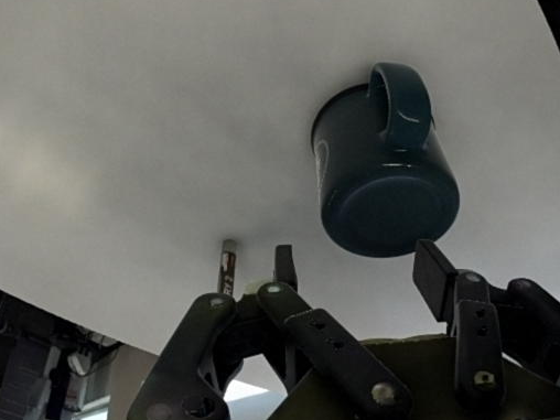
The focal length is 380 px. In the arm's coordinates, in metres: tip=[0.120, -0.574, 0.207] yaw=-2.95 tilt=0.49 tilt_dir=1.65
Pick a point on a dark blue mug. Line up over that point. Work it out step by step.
Dark blue mug: at (362, 142)
Going straight down, the gripper lands at: (331, 93)
Gap right in the image ≈ 0.014 m
Gap up in the image ≈ 0.003 m
Image right, in the arm's axes = (cos(yaw), sin(yaw)) = (cos(-2.95), sin(-2.95)) = (-0.982, -0.190)
Image up, in the arm's axes = (-sin(yaw), cos(yaw)) = (0.190, -0.982)
Move = gap right * image right + gap up * image up = 0.014 * (-0.982, -0.190) + 0.003 * (0.190, -0.982) = (-0.013, -0.006) m
Goal = tip + move = (0.120, -0.574) + (-0.013, -0.006) = (0.107, -0.580) m
Length of the move = sqrt((-0.013)^2 + (-0.006)^2) = 0.014 m
Lined up to begin with (within 0.02 m)? 0.014 < 0.02, so yes
